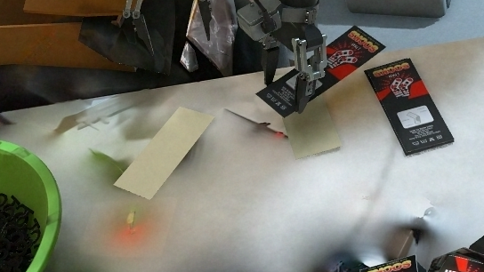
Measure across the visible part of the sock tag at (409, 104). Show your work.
Actual span ≈ 6.6 cm
Edges: (388, 115), (430, 95)
Span in pixels = sqrt((430 - 388)^2 + (115 - 95)^2) = 47 px
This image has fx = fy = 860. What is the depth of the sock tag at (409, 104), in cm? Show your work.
Distance from the camera = focal length * actual span / span in pixels = 860 * 6.6 / 47 = 120.8 cm
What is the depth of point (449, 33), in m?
1.639
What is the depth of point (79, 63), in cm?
140.8
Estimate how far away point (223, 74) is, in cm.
136.6
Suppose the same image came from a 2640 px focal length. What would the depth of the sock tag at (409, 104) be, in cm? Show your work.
Distance from the camera = focal length * actual span / span in pixels = 2640 * 6.6 / 47 = 370.7 cm
